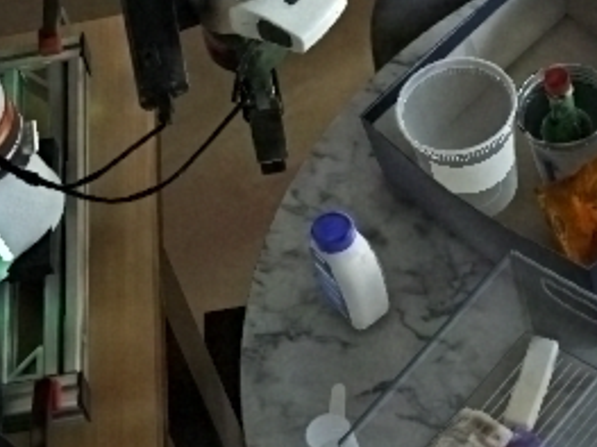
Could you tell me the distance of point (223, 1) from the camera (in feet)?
5.397

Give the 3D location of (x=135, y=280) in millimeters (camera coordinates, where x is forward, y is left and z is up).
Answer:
(2165, 171, -59)

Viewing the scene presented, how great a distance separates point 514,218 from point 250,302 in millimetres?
275

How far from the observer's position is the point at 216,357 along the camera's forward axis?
2820 mm

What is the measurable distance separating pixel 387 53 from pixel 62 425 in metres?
0.582

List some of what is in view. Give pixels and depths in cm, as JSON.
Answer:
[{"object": "orange packet", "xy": [586, 225], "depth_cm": 196.8}, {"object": "white plastic container", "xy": [459, 141], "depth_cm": 211.4}, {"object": "small off-white block", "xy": [518, 411], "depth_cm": 191.7}, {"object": "transparent box", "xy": [500, 332], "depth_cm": 195.3}]

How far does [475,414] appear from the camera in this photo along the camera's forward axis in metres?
1.922

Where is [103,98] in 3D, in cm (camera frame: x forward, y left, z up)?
(233.2, 22.0, 14.1)

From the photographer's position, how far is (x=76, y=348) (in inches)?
81.74

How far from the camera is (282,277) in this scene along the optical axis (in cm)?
209.3

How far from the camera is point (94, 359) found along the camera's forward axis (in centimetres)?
211.3

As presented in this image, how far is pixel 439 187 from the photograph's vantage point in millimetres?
1980

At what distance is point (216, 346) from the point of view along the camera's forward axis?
9.291 feet
